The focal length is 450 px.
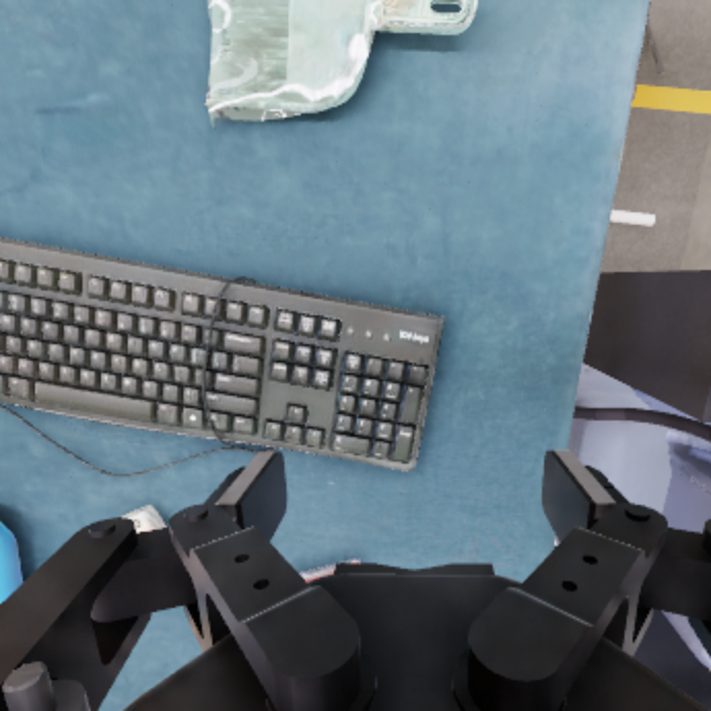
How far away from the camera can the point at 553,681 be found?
4.8 cm

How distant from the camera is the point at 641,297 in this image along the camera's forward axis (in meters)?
0.53

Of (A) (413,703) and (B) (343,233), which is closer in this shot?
(A) (413,703)

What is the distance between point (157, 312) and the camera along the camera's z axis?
1.388 ft

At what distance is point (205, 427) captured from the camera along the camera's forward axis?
43.5 centimetres

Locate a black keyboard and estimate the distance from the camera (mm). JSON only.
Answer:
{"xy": [95, 353], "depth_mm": 432}

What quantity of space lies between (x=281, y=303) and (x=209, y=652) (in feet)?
1.16

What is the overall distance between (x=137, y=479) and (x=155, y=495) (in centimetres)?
2.5

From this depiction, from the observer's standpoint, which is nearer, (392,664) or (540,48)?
(392,664)

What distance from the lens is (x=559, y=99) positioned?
369mm

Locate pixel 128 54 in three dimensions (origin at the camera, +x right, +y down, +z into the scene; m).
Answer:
(-0.175, -0.233, 0.409)

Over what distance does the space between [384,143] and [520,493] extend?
34.3 cm

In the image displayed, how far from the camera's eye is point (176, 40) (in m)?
0.40

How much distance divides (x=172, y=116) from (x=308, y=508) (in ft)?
1.21

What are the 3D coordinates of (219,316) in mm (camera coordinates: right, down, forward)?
(-113, -27, 411)

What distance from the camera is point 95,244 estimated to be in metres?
0.44

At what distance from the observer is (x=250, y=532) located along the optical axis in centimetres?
8.8

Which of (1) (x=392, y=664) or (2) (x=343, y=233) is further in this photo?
(2) (x=343, y=233)
